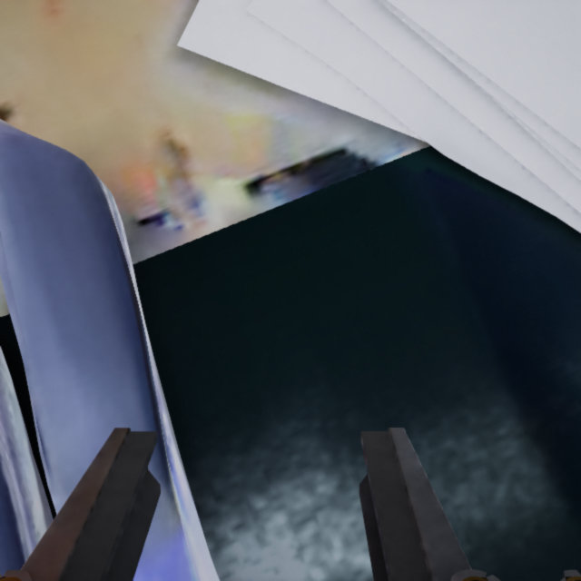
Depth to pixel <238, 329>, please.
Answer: Approximately 0.33 metres
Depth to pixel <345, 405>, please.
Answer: Approximately 0.32 metres
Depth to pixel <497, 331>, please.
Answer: Approximately 0.33 metres
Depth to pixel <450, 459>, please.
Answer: Approximately 0.32 metres
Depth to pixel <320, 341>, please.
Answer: Approximately 0.33 metres
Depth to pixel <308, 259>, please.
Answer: Approximately 0.33 metres
